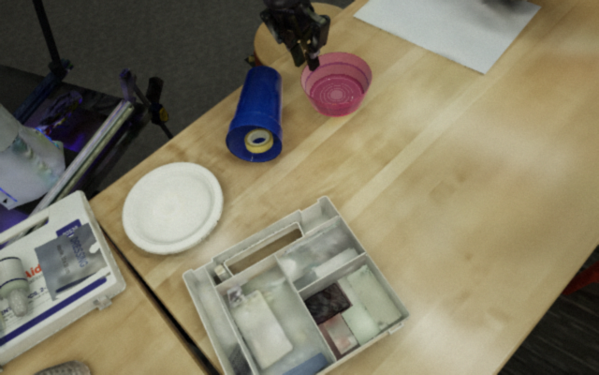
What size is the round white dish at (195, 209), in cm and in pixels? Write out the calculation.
Actual size ≈ 15.4 cm
Edge pixels: (125, 231), (219, 184)
Size in pixels = sqrt((219 - 125)^2 + (231 - 184)^2) = 105 px
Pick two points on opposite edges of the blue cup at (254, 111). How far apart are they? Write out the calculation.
Actual size ≈ 16.1 cm
Edge pixels: (254, 67), (254, 162)
Size in pixels = 162 - 67 = 95 px
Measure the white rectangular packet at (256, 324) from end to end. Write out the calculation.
Actual size ≈ 9.1 cm
Edge pixels: (242, 301), (279, 360)
Size in pixels = sqrt((279 - 242)^2 + (360 - 301)^2) = 70 px
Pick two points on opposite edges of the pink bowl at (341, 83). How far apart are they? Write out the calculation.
Actual size ≈ 12.2 cm
Edge pixels: (307, 98), (369, 67)
Size in pixels = sqrt((369 - 307)^2 + (98 - 67)^2) = 69 px
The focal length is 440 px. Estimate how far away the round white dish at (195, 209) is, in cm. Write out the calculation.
Depth = focal length * actual size / size in pixels = 440 * 15.4 / 105 = 64.5 cm
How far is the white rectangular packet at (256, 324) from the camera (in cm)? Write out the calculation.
Depth = focal length * actual size / size in pixels = 440 * 9.1 / 70 = 57.2 cm
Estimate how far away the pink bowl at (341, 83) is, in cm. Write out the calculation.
Depth = focal length * actual size / size in pixels = 440 * 12.2 / 69 = 77.8 cm
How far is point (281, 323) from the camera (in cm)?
57.7
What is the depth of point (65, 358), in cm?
58.5
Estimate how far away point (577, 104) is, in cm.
71.2
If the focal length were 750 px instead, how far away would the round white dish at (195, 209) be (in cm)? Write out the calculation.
Depth = focal length * actual size / size in pixels = 750 * 15.4 / 105 = 110.0 cm
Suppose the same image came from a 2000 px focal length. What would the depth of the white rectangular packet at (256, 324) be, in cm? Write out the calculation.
Depth = focal length * actual size / size in pixels = 2000 * 9.1 / 70 = 260.0 cm
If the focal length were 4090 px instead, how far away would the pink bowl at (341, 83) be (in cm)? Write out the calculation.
Depth = focal length * actual size / size in pixels = 4090 * 12.2 / 69 = 723.2 cm
